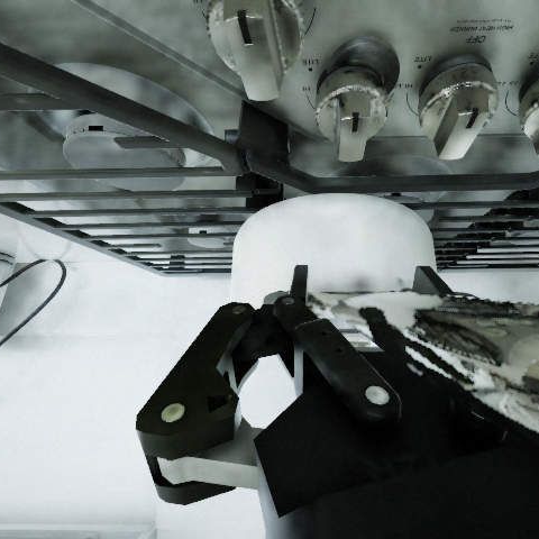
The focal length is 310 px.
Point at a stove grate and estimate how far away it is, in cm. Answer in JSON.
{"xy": [7, 57], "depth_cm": 13.1}
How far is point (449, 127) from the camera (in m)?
0.171
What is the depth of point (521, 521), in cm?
3.6
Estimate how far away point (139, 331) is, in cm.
61.3
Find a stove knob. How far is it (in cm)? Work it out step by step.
Location: (450, 106)
Edge pixels: (427, 87), (482, 127)
Apparent size = √((482 - 427)² + (127 - 87)²) = 68 px
Physical size ≈ 3.8 cm
Distance from the camera = focal length · physical size / apparent size = 310 · 3.8 / 68 = 17.3 cm
